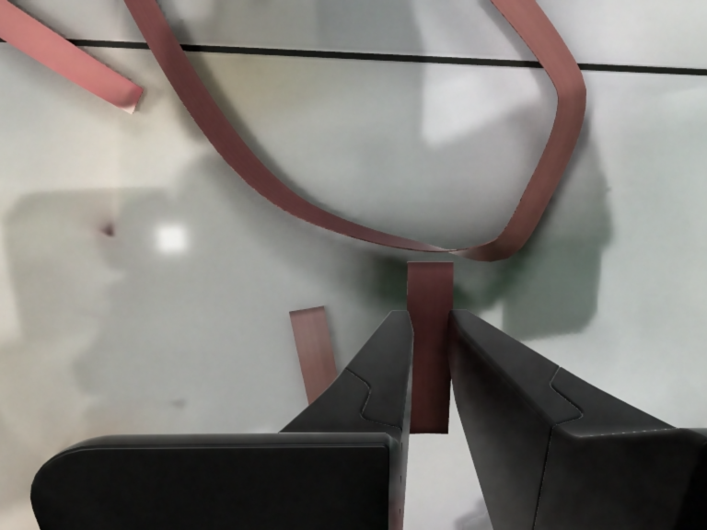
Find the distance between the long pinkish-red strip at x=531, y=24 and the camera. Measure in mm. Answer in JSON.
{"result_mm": 150}

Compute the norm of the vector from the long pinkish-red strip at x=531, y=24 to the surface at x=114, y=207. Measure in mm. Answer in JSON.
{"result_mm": 143}

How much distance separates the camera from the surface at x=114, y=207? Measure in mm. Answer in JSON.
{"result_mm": 141}

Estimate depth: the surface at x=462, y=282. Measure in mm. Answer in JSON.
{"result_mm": 175}

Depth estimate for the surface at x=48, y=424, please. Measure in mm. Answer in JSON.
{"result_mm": 148}

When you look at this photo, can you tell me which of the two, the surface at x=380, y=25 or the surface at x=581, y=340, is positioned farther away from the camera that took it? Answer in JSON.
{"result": "surface at x=581, y=340"}

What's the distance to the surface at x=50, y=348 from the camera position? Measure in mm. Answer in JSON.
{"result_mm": 144}

